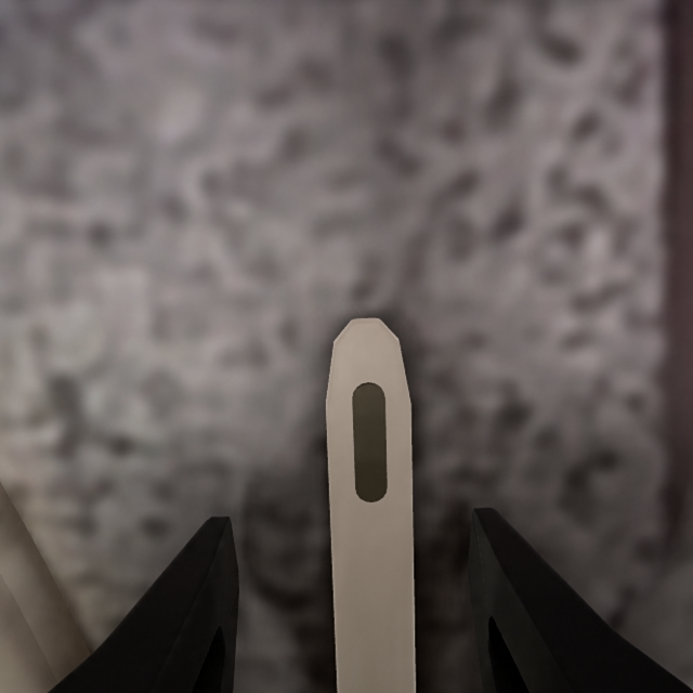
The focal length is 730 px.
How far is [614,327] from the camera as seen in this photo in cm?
10.9

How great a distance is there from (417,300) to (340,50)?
0.036 metres

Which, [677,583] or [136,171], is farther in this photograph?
[677,583]

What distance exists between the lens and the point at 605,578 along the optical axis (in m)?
0.120

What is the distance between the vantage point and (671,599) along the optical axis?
0.399 ft

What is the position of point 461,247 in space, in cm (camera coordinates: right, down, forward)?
(1.6, -1.4, 10.5)

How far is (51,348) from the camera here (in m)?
0.106

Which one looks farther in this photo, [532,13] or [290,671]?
[290,671]

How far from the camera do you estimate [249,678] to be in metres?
0.122

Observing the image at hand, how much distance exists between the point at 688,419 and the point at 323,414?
0.056 m

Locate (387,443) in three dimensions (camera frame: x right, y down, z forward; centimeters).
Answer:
(0.6, 1.4, 10.3)

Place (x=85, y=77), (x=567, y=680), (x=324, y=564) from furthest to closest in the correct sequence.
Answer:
(x=324, y=564) → (x=85, y=77) → (x=567, y=680)

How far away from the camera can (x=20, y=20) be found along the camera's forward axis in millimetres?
94

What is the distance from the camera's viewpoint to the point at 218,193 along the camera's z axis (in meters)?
0.101

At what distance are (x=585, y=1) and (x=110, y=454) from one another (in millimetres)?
92

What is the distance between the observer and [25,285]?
104mm

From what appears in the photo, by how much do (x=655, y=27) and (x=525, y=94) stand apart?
0.062 feet

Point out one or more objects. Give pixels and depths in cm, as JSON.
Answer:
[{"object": "white toothbrush", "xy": [373, 462], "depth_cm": 10.3}]
